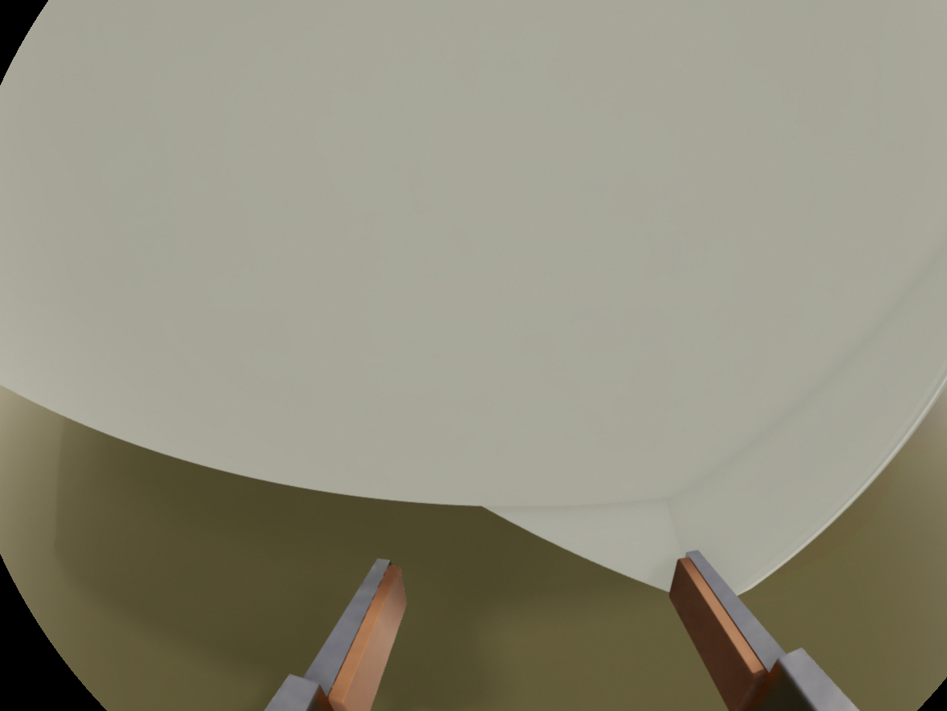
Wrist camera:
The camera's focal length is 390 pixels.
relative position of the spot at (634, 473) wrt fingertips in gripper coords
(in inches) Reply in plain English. I'd say 1.0 inches to the right, 1.2 inches up and 0.3 inches forward.
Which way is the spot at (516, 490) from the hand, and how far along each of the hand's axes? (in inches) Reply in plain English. 0.3 inches to the left, 1.1 inches up and 0.4 inches forward to get there.
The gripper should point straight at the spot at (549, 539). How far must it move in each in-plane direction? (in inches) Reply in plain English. Roughly 0.1 inches to the right and 0.4 inches up.
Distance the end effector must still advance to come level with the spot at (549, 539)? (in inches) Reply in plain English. 0.5 inches.
